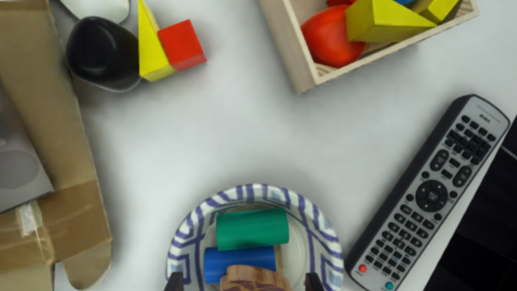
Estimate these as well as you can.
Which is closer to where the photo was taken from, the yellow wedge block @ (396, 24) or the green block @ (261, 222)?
It's the yellow wedge block.

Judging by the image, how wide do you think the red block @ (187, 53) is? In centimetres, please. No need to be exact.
I'd say 3 centimetres.

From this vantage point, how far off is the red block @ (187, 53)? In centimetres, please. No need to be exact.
I'd estimate 20 centimetres.

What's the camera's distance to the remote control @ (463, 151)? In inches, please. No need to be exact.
9 inches from the camera.

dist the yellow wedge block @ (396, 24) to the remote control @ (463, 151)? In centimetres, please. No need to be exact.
Looks like 14 centimetres.

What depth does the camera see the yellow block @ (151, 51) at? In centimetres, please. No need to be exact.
About 20 centimetres.

